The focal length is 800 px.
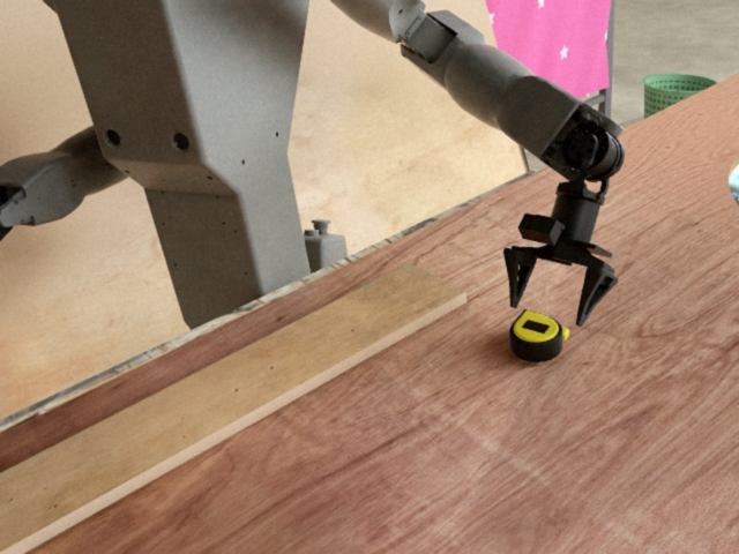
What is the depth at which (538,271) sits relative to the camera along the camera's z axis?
120.3 cm

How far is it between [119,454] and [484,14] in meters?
1.793

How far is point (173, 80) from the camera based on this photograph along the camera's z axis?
1042mm

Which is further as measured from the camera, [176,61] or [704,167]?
[704,167]

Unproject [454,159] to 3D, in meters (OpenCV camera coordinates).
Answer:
(0.244, -0.337, 2.299)

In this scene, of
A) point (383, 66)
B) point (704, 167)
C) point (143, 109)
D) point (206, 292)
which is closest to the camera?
point (143, 109)

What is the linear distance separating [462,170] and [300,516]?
160.5 centimetres

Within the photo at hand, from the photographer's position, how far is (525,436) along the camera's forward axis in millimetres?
914

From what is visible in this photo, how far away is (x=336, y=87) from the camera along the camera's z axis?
2.077 m

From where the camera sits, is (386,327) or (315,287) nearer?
(386,327)

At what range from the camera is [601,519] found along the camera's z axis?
803 millimetres

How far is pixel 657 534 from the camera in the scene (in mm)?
779

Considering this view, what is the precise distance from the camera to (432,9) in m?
2.219

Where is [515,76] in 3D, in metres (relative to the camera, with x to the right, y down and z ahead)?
(0.207, -0.284, 1.135)

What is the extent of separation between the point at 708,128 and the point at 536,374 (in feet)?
2.709

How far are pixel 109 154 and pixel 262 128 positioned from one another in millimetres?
228

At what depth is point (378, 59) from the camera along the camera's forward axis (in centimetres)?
213.7
